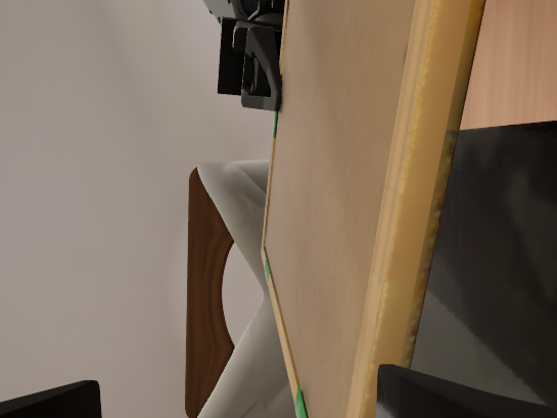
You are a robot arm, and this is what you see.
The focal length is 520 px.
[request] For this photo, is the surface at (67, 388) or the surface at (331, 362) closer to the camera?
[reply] surface at (67, 388)
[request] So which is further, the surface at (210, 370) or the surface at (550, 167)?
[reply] surface at (210, 370)
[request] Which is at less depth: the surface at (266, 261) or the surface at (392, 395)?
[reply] surface at (392, 395)
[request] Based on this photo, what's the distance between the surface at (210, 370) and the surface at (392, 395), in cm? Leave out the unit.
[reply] 77.5
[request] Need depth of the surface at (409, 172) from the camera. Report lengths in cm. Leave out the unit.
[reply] 13.2
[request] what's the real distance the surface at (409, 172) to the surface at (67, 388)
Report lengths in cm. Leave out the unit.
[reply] 9.2
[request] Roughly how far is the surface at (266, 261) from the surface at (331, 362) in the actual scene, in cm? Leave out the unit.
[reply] 19.9
